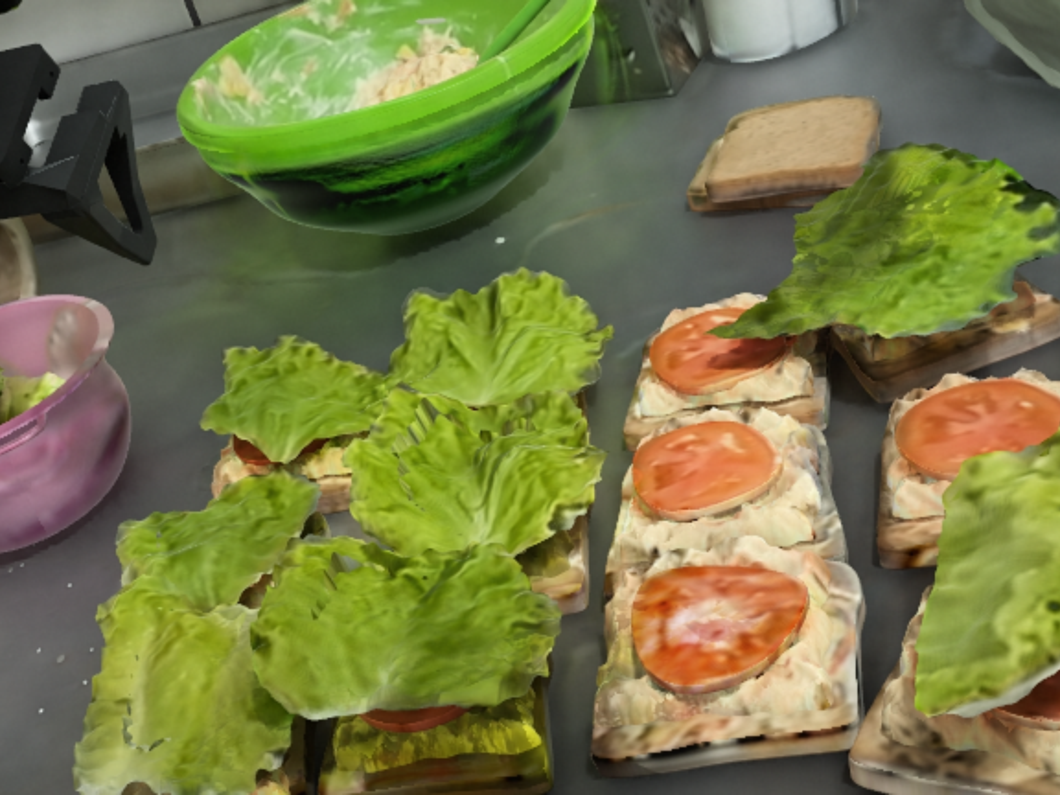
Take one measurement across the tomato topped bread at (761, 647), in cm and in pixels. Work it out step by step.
Physical size ≈ 9.3 cm
Endpoints: (598, 668), (861, 635)
Apparent size = √((861 − 598)² + (668 − 635)²) = 265 px
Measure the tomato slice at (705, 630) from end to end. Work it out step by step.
Physical size ≈ 6.0 cm
Endpoints: (631, 630), (800, 630)
Apparent size = 800 − 631 = 169 px
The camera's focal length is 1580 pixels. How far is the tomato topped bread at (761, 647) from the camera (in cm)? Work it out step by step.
Depth = focal length × physical size / apparent size = 1580 × 9.3 / 265 = 55.4 cm
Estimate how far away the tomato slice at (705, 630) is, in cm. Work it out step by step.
Depth = focal length × physical size / apparent size = 1580 × 6.0 / 169 = 56.1 cm
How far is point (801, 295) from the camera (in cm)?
68.9
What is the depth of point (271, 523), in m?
0.700
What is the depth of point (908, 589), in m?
0.581
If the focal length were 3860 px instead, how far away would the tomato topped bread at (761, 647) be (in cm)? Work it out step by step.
Depth = focal length × physical size / apparent size = 3860 × 9.3 / 265 = 135.5 cm
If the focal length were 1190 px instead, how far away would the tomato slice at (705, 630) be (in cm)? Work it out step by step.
Depth = focal length × physical size / apparent size = 1190 × 6.0 / 169 = 42.2 cm
